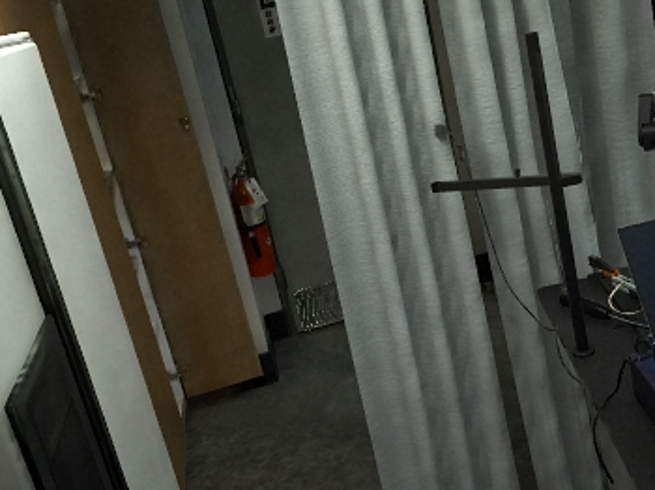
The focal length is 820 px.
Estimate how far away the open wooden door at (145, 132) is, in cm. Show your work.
Physical span ≈ 31.9 cm
Edge pixels: (106, 144), (190, 119)
Apparent span = √((190 - 106)² + (144 - 119)²) = 88 px
Depth = focal length · physical span / apparent span = 820 · 31.9 / 88 = 297.2 cm
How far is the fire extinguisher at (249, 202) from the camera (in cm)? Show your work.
Physical span ≈ 51.2 cm
Edge pixels: (239, 162), (267, 274)
Apparent span = √((267 - 239)² + (274 - 162)²) = 115 px
Depth = focal length · physical span / apparent span = 820 · 51.2 / 115 = 365.1 cm
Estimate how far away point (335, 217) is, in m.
2.17
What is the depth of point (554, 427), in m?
2.31
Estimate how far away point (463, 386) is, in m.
2.33
